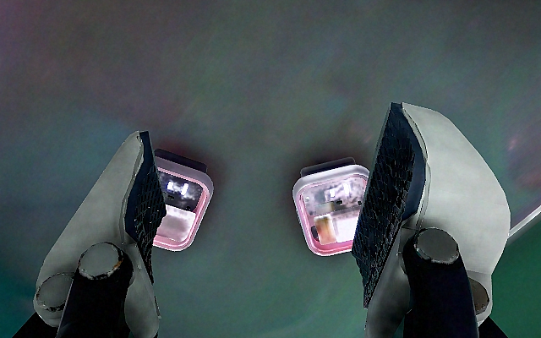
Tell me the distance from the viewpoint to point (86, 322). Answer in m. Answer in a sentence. Seen from the camera, point (86, 322) lies at a depth of 0.070 metres.
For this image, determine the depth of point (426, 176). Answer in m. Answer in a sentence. Point (426, 176) appears at a camera distance of 0.084 metres.
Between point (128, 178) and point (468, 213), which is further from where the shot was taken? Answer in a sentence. From the camera's viewpoint, the farther of point (468, 213) and point (128, 178) is point (128, 178).
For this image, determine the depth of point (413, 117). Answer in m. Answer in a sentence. The distance from the camera to point (413, 117) is 0.094 metres.
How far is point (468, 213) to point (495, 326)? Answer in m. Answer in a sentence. distance from point (468, 213) to point (495, 326) is roughly 0.025 metres
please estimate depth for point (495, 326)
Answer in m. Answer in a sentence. The camera sees point (495, 326) at a depth of 0.089 metres.
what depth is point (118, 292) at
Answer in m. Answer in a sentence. The depth of point (118, 292) is 0.079 metres.
